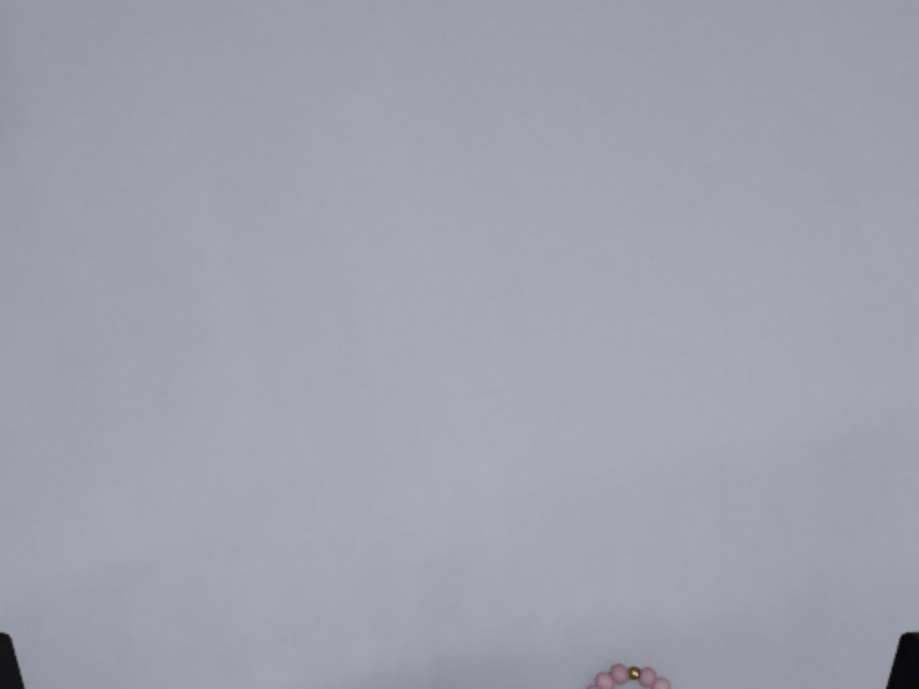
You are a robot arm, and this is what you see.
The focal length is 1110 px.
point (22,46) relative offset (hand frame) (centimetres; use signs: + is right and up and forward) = (-13.0, 1.3, 25.5)
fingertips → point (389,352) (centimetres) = 18.7
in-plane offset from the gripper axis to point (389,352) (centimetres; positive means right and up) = (-1.7, -5.3)
